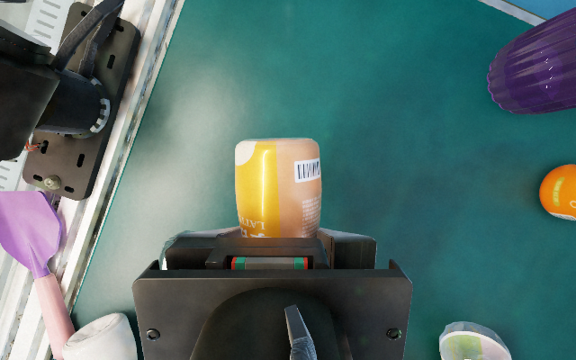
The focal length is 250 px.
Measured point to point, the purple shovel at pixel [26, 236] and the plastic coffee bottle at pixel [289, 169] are 13.0in apart.
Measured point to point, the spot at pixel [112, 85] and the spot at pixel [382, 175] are 12.1in apart.
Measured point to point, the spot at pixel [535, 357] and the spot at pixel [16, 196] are 24.9in apart.
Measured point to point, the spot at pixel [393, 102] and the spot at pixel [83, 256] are 15.9in apart.
